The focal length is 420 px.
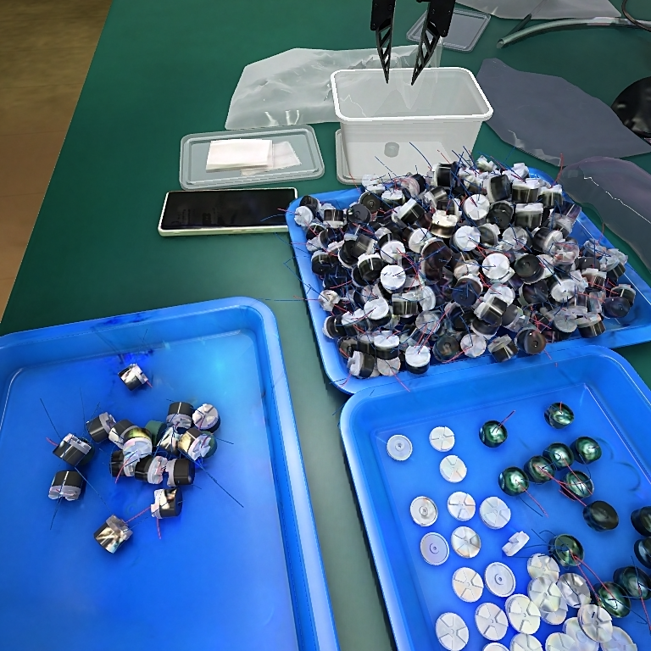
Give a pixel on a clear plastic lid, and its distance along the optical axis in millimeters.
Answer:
(197, 161), 564 millimeters

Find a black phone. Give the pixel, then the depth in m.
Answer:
[195,212], 0.491 m

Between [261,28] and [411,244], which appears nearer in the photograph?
[411,244]

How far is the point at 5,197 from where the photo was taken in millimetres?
1685

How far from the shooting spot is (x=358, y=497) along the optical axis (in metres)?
0.29

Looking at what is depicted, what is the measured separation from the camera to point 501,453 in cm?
33.6

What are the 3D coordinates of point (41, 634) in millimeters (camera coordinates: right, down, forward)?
(-182, 198, 267)

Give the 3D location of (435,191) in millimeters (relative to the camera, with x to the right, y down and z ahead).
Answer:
(98, -119, 370)

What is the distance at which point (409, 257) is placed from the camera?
33.9 centimetres

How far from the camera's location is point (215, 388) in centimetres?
36.8

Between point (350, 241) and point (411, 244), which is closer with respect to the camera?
point (411, 244)

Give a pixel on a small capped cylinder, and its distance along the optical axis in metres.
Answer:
(136,441), 0.303 metres

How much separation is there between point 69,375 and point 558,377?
0.43 metres

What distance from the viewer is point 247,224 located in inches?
18.90

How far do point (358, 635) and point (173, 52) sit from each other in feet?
2.97

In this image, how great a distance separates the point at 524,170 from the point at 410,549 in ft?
1.01

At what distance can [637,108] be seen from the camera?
0.60 meters

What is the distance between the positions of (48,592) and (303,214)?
1.233ft

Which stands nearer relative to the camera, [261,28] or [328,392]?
[328,392]

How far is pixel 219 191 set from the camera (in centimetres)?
51.4

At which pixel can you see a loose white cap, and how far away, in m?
(498, 575), 0.282 m
